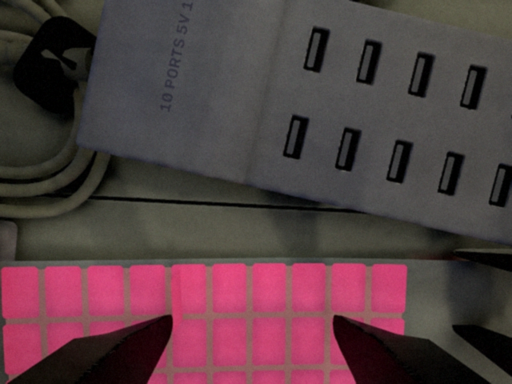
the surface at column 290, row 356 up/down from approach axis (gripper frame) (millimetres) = down 15
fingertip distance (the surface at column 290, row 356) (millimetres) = 22
